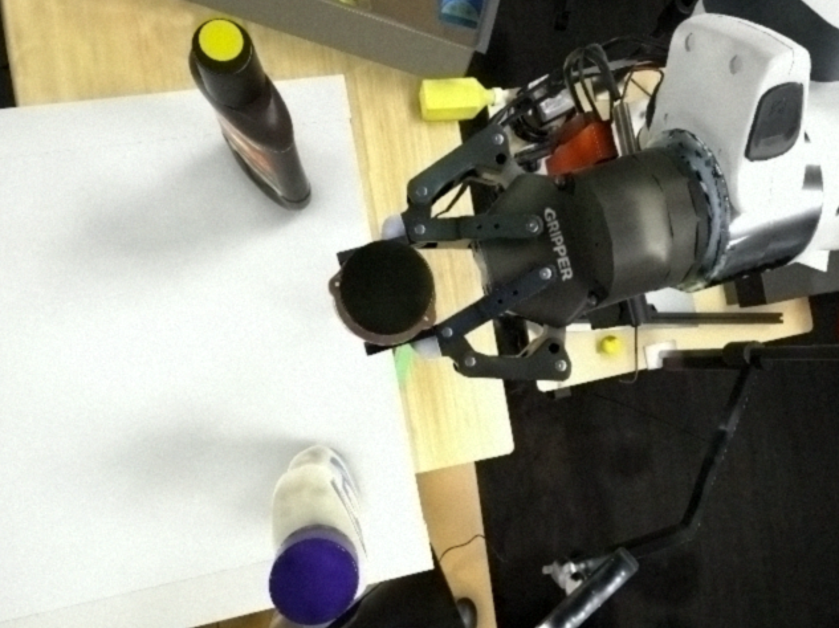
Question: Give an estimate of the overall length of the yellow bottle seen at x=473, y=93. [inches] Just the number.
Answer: 5.4

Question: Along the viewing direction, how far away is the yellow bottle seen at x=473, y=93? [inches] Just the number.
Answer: 31.5

